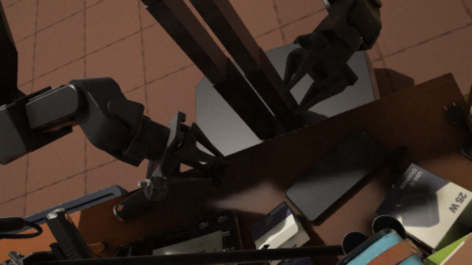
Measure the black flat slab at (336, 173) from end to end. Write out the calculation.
Actual span ≈ 17.0 cm
Opposite edges: (296, 209), (374, 141)
Apparent span = sqrt((374 - 296)^2 + (209 - 141)^2) = 103 px
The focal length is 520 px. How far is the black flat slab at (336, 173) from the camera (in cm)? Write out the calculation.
Distance = focal length * actual span / apparent span = 520 * 17.0 / 103 = 85.8 cm
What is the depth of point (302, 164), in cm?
90.4
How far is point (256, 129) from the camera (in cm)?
161.5
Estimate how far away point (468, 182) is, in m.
0.778
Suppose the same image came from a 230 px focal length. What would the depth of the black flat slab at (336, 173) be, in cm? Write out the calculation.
Distance = focal length * actual span / apparent span = 230 * 17.0 / 103 = 38.0 cm
